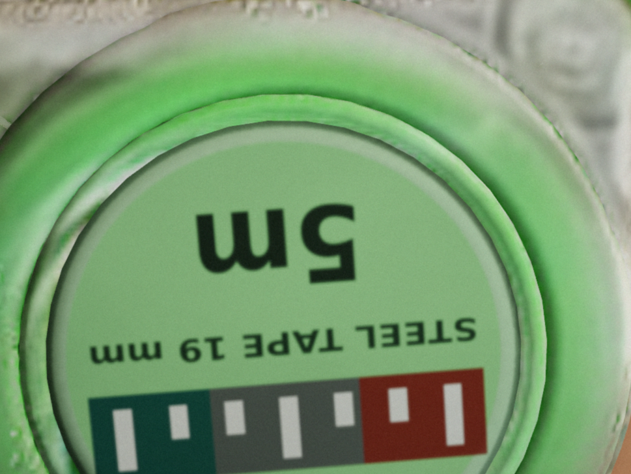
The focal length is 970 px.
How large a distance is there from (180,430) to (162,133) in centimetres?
2.5

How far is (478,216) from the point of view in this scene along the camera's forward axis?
3.13 inches

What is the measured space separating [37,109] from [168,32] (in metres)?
0.012

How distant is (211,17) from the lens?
77mm

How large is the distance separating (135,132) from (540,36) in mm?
34

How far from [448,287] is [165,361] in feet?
0.079

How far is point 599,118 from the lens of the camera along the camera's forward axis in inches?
3.14

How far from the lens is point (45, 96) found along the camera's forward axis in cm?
7.7

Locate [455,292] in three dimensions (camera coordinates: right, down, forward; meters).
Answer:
(0.012, 0.005, 0.080)

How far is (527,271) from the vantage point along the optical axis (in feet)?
0.262

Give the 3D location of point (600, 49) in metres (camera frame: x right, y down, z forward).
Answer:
(0.023, -0.015, 0.079)

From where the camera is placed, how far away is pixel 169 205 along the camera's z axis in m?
0.078

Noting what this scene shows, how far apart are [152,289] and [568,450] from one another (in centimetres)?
3.8

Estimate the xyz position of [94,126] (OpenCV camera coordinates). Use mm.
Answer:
(-18, -9, 77)

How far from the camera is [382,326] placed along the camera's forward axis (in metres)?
0.080

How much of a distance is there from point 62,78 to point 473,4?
34mm

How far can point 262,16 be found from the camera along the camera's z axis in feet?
0.252

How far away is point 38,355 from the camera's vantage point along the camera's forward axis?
79mm
